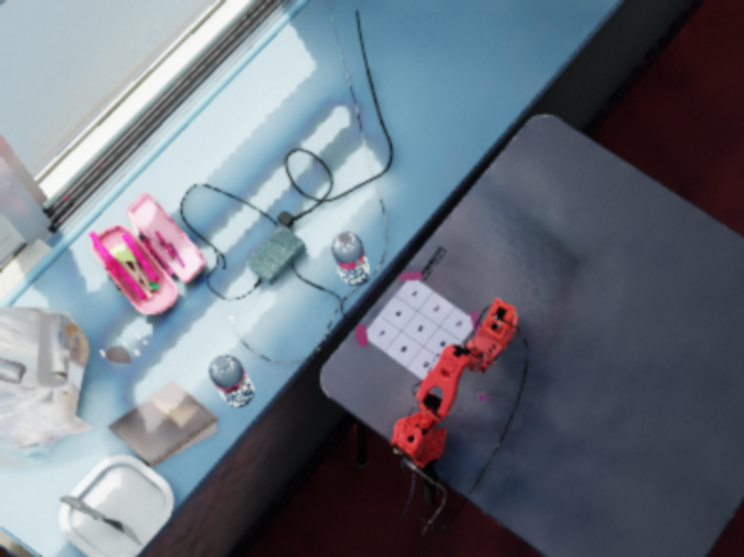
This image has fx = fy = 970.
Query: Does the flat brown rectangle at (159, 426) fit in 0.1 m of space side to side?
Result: No.
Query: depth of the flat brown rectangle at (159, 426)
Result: 2.02 m.
